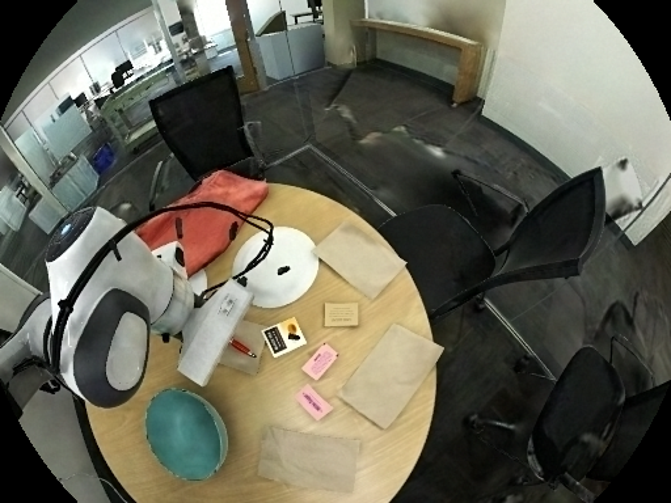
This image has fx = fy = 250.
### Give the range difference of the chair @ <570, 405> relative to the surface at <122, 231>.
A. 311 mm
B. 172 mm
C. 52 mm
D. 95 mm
A

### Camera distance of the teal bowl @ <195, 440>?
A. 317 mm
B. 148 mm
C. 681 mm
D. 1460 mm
A

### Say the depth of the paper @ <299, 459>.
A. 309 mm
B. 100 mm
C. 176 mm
A

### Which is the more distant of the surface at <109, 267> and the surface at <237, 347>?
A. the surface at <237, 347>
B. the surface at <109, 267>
A

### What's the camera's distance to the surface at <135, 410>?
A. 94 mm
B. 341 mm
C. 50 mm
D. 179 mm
B

